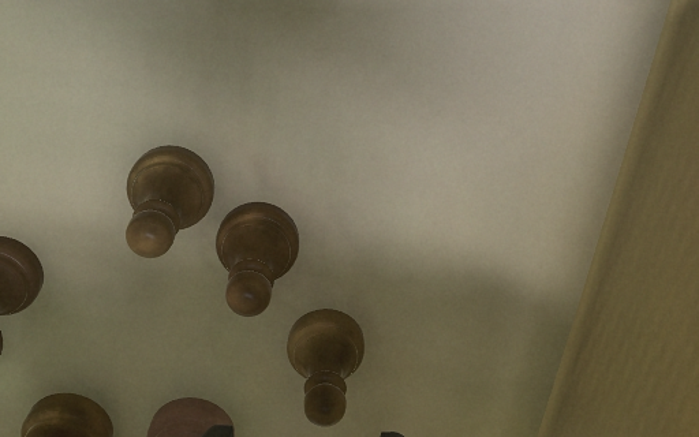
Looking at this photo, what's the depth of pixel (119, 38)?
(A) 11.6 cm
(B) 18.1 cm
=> A
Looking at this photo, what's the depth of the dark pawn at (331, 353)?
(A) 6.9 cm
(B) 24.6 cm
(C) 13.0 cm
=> C
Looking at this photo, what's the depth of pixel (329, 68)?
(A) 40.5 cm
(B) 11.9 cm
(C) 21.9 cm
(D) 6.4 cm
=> B
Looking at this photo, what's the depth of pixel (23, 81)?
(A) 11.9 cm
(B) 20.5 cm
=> A
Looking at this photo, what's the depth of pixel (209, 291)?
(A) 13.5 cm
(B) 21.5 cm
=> A
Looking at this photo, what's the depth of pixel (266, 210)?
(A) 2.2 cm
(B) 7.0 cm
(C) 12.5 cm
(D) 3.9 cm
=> C
